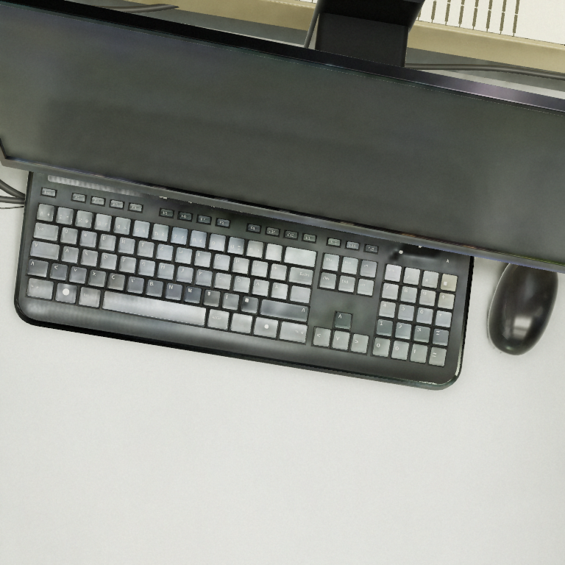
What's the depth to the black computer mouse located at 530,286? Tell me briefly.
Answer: Looks like 1.248 m.
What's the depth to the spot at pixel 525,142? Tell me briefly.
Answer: Looks like 0.839 m.
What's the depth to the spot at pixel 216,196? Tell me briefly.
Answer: Looks like 1.064 m.
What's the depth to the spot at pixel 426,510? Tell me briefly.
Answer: Looks like 1.225 m.
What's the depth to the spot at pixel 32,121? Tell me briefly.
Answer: Looks like 0.965 m.
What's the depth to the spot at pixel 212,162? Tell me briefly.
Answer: Looks like 0.985 m.
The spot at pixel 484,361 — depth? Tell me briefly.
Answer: Close to 1.265 m.
